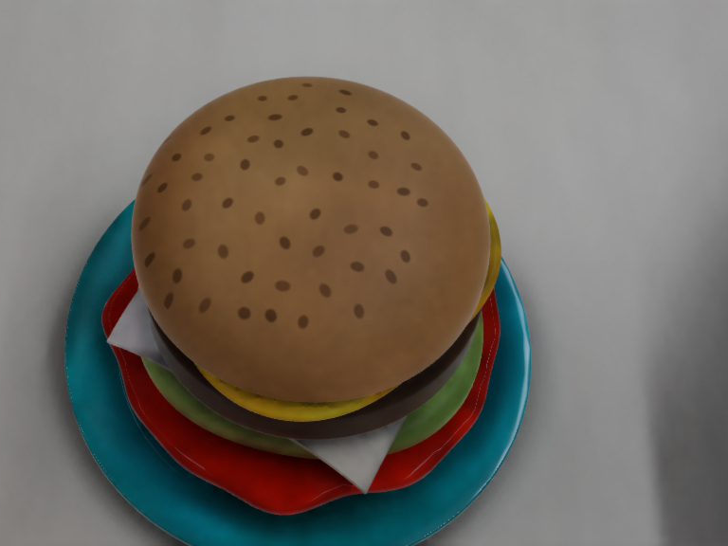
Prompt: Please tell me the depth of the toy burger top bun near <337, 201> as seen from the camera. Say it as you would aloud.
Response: one hundred ninety-three millimetres

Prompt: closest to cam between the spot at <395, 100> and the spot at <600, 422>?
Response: the spot at <395, 100>

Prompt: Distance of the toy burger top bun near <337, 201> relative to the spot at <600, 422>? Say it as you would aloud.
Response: ninety-five millimetres

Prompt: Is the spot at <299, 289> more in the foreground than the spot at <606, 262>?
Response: yes

